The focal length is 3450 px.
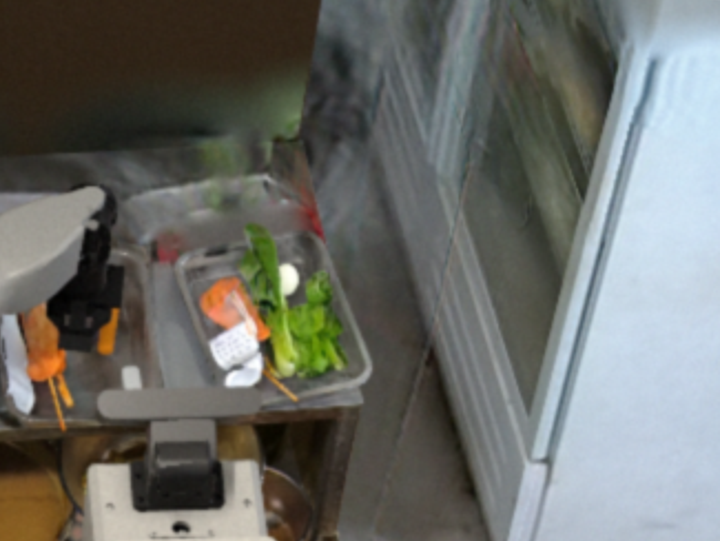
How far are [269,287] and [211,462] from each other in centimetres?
93.1

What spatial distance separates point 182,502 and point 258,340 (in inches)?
31.32

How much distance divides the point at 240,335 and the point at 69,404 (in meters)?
0.238

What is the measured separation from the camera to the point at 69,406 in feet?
14.330

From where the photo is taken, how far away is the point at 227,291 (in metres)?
4.492

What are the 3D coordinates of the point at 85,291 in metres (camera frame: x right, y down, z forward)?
(-0.338, 0.026, 4.244)

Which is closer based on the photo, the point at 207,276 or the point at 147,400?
the point at 147,400

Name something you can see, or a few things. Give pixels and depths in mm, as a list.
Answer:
- lettuce [326,349]: 4464 mm
- pak choi [255,273]: 4504 mm

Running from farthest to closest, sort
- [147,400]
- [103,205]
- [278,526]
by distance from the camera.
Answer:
[278,526] > [103,205] > [147,400]

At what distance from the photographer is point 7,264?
4.060 meters

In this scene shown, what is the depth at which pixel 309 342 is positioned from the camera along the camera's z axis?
4.467 m

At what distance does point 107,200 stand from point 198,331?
316 mm

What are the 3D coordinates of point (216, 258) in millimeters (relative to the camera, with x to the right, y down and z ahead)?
(-189, -16, 4526)

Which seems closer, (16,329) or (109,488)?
(109,488)

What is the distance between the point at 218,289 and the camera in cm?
449.3

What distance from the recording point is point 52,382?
4361 mm

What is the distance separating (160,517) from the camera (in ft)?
12.014

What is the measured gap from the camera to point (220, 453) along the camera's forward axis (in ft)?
15.477
